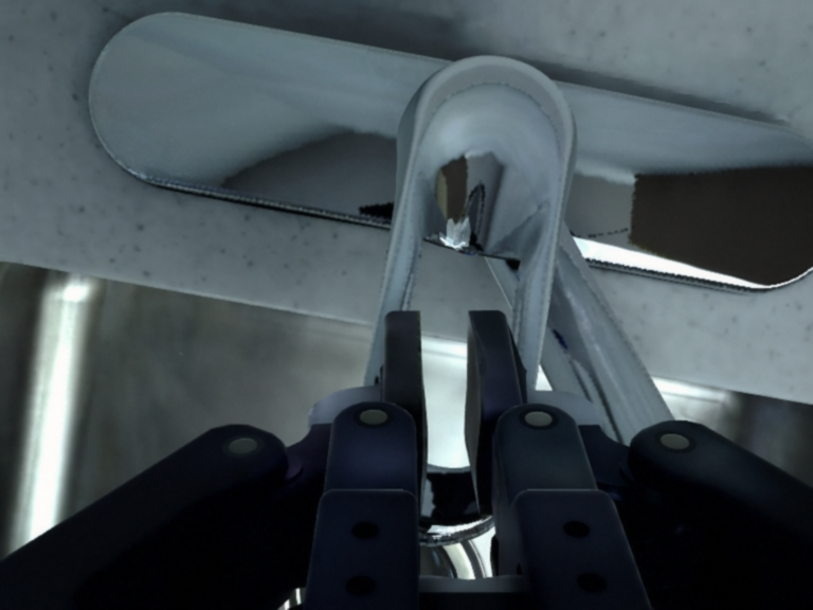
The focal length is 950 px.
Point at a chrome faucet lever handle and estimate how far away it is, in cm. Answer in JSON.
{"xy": [507, 131], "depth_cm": 22.1}
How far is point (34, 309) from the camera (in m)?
0.468
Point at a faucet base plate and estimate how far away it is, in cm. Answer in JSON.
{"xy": [200, 117], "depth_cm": 31.2}
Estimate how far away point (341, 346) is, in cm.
48.3
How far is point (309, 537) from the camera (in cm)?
13.4
